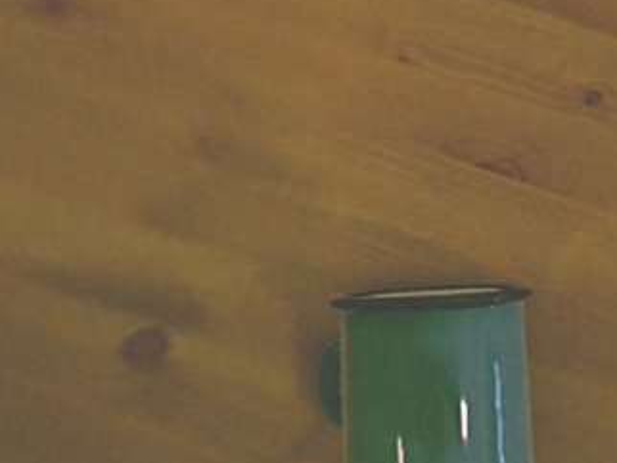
<question>Range to the mug at pixel 426,431?</question>
<answer>15.6 cm or so.</answer>
<question>what is distance of point 77,379 to the camera</question>
<answer>30.6 cm from the camera.</answer>
<question>Looking at this photo, is point 338,421 or point 75,437 farther from where the picture was taken?</question>
<answer>Point 75,437.</answer>
